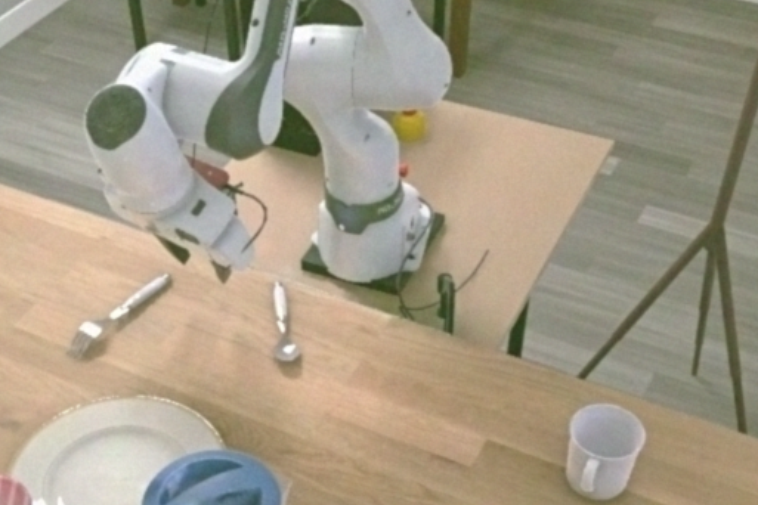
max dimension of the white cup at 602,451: 11 cm.
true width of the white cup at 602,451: 8 cm.
